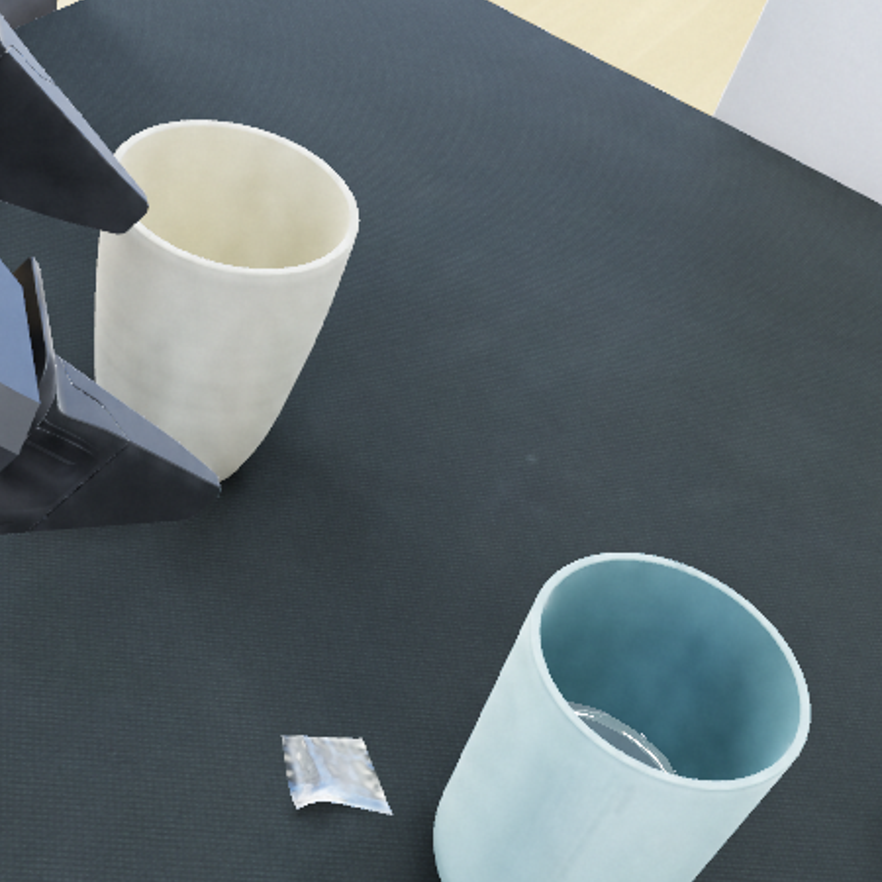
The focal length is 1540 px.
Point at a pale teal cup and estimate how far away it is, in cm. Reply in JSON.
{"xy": [634, 647], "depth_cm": 41.7}
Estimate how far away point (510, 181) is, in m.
0.713
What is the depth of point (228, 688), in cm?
46.9
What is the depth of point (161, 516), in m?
0.296
